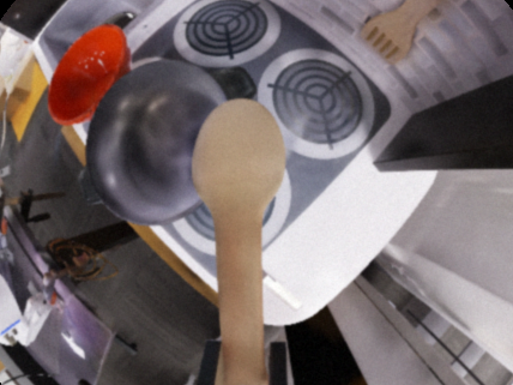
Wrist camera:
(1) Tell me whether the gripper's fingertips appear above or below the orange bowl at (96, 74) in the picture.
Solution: below
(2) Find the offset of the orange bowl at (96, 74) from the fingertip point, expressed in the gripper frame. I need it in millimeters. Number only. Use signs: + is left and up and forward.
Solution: (184, 186, 143)
